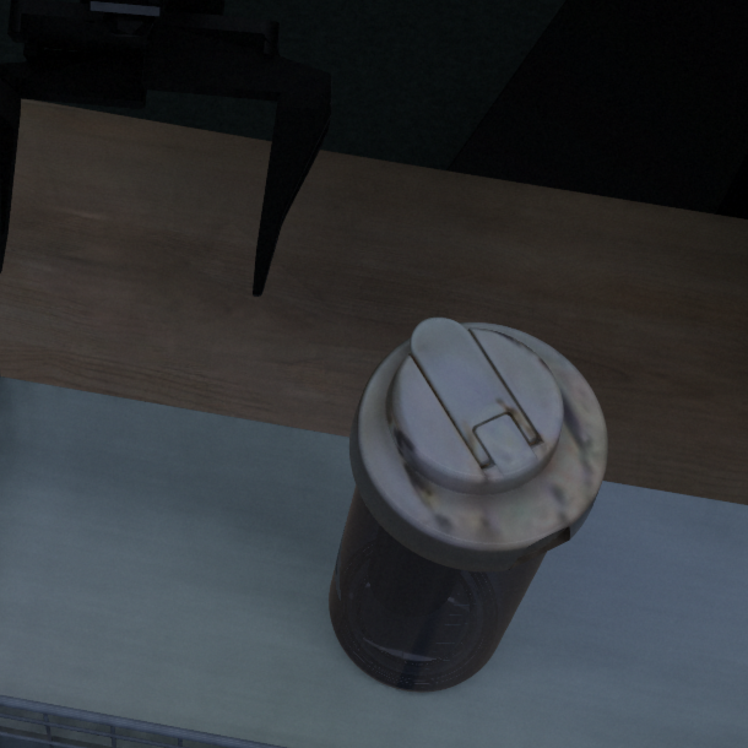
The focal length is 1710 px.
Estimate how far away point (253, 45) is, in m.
0.64
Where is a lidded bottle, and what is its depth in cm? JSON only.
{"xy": [442, 446], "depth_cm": 53.5}
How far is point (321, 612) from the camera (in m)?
0.69
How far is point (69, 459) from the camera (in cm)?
72.5
